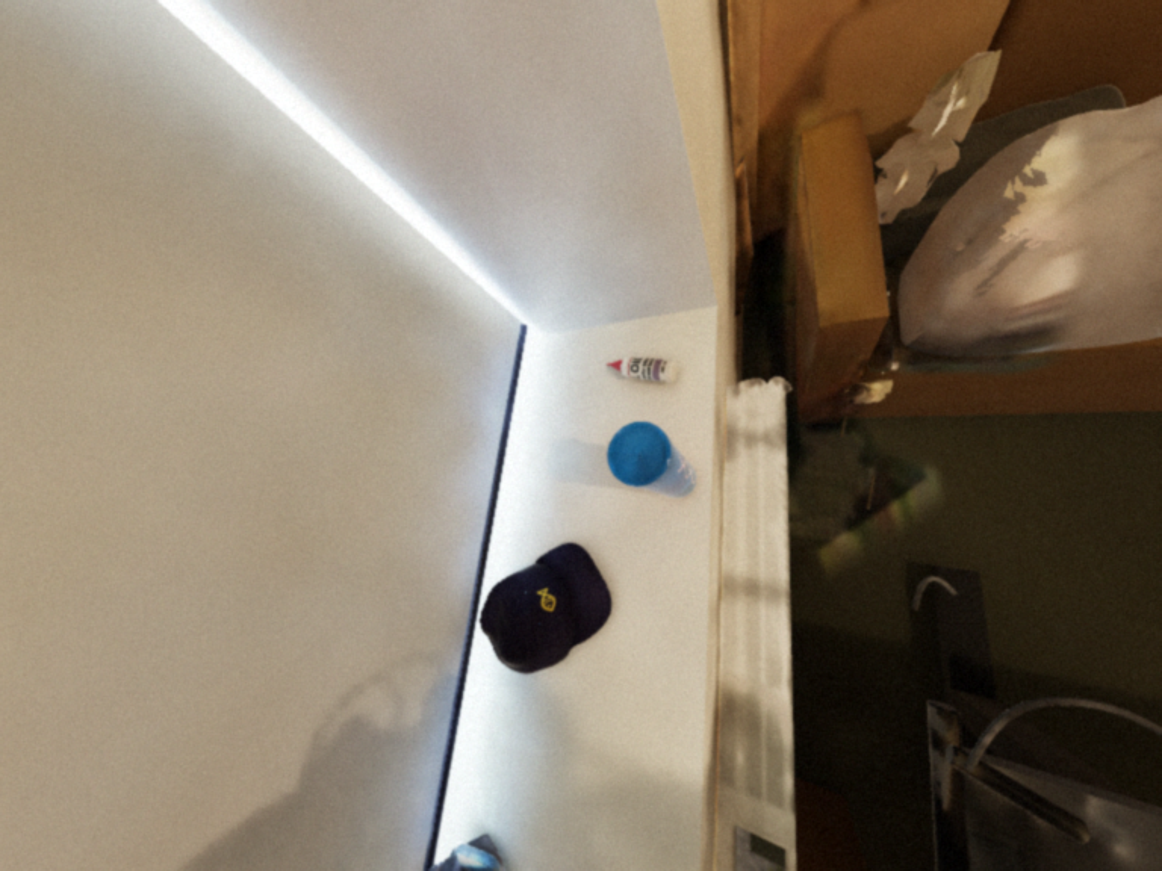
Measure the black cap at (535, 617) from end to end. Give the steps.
Physical span ≈ 22.6 cm
Endpoints: (491, 644), (602, 577)
Span in pixels = sqrt((602 - 491)^2 + (644 - 577)^2) = 130 px
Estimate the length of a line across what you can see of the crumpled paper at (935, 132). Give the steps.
Physical span ≈ 12.2 cm
Endpoints: (914, 116), (959, 151)
Span in pixels = sqrt((959 - 914)^2 + (151 - 116)^2) = 57 px
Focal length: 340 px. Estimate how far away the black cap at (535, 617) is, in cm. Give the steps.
Distance from the camera = focal length * physical span / span in pixels = 340 * 22.6 / 130 = 59.1 cm
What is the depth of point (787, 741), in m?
0.557
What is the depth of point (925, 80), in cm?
69.6
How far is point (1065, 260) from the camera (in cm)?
51.1
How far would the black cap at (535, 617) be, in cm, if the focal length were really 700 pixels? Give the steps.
Distance from the camera = focal length * physical span / span in pixels = 700 * 22.6 / 130 = 121.7 cm
